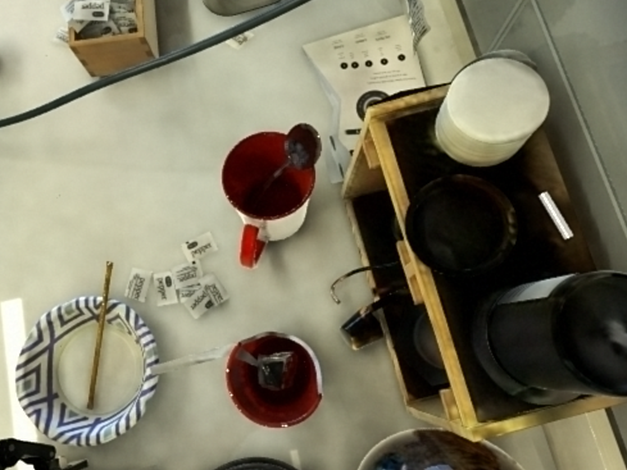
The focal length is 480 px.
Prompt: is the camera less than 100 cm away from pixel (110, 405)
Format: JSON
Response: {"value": true}

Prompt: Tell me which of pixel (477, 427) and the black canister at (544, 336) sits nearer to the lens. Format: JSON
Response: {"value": "black canister at (544, 336)"}

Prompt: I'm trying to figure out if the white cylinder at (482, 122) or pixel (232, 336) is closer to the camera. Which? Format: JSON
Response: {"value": "white cylinder at (482, 122)"}

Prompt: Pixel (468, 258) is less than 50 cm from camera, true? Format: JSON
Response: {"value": true}

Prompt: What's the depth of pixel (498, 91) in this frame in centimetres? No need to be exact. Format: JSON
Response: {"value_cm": 34}

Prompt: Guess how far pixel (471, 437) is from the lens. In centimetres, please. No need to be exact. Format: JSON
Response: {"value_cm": 33}

